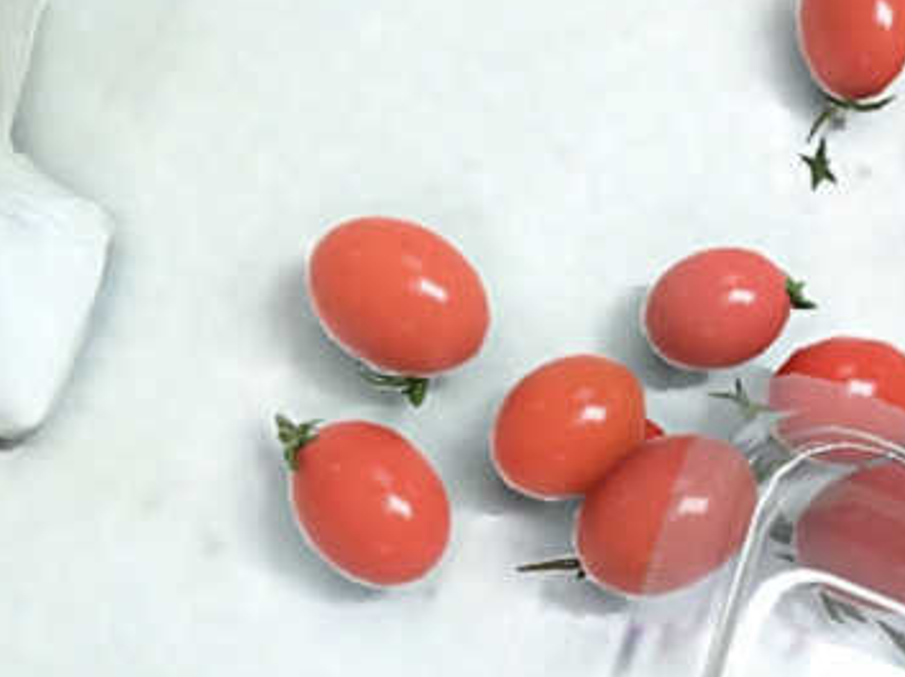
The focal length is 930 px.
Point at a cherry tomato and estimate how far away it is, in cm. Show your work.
Position in the image: (604, 420)
Opposite edges: (506, 480), (626, 366)
Size in the image = sqrt((626 - 506)**2 + (480 - 366)**2) = 166 px
Actual size ~ 2.8 cm
Depth = focal length * actual size / size in the image = 930 * 2.8 / 166 = 15.7 cm
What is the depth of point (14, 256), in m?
0.154
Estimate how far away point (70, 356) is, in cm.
15.8
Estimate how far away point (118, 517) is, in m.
0.156
